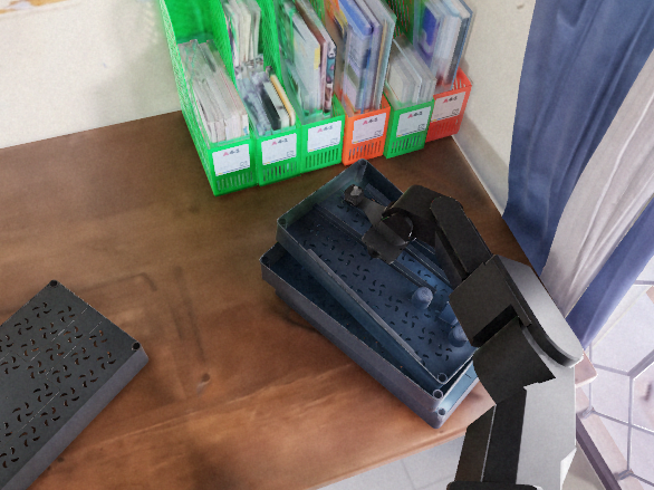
Operator: What is the distance between the green file holder seen at 290,141 and the surface at 457,101, measured point to point? In m, please. No need to be exact. Format: JSON
Robot: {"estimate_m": 0.4}
Operator: What is the direct line distance between the dark perforated tray seen at 25,470 and the orange file holder seen at 369,128? In m, please. No need to be exact. Format: JSON
Robot: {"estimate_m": 0.9}
Operator: Compute the depth of the dark perforated tray seen at 25,470 in camera coordinates. In m, please. No need to be exact. Format: JSON
Robot: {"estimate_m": 1.0}
Operator: Range to the green file holder seen at 290,141? In m, please. No need to be exact. Format: JSON
Robot: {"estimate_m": 1.3}
Operator: please estimate depth for the book seen at 321,47
In m, please. No need to be exact. Format: JSON
Robot: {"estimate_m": 1.2}
Operator: I want the depth gap: how far behind the pale curtain seen at 645,163 is the orange file holder seen at 369,128? In m, please. No need to be exact. Format: JSON
Robot: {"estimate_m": 0.5}
